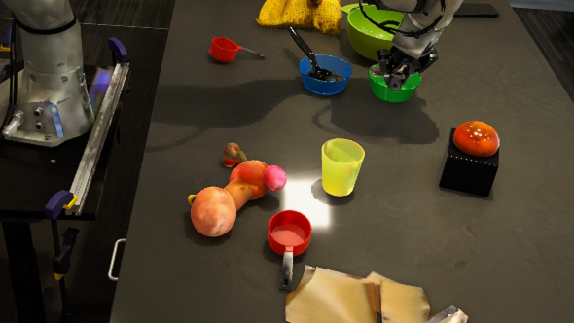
Question: How far from the yellow cup at (x=343, y=151) is the blue bowl at (x=346, y=71)?
Answer: 0.35 m.

Question: Is the distance from the camera to the surface at (x=428, y=285) greater than the distance to the yellow knitted cloth at (x=302, y=17)?
Answer: No.

Question: The brown paper napkins at (x=335, y=316) is how far from the camera?
Answer: 1.06 m.

Question: Find the depth of the yellow cup at (x=343, y=151).
Answer: 1.31 m.

Question: The blue bowl at (x=346, y=71) or the black box at (x=465, y=148), farther from camera?
Answer: The blue bowl.

Question: Say whether the orange knobbly toy at (x=221, y=201) is located less than 2 m from the camera that shot this.
Answer: Yes.

Question: Distance of the surface at (x=137, y=201) from the lens?
Answer: 1.24 m.

Question: Does the surface at (x=296, y=152) appear closer to the camera than the surface at (x=294, y=11) in this picture?
Answer: Yes.

